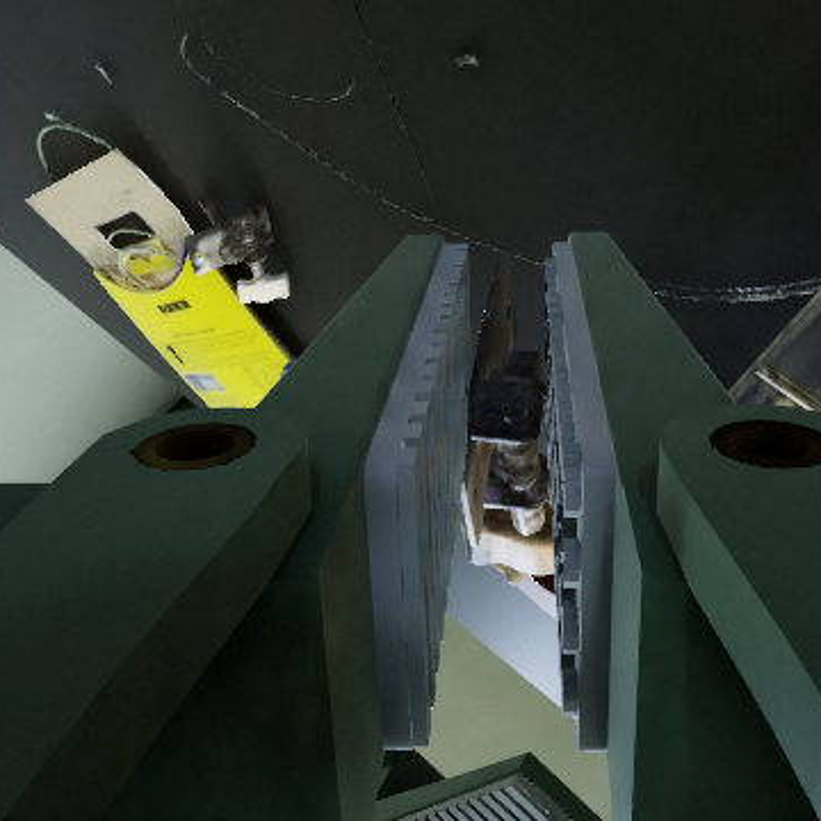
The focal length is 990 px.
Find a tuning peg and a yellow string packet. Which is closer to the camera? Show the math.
Tuning peg: at (226, 242), depth: about 39.7 cm
Yellow string packet: at (224, 338), depth: about 47.8 cm
Compare the depths: 39.7 < 47.8
Closer: tuning peg
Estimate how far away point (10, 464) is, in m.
0.920
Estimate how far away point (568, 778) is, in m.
1.324
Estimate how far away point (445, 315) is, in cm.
9.2
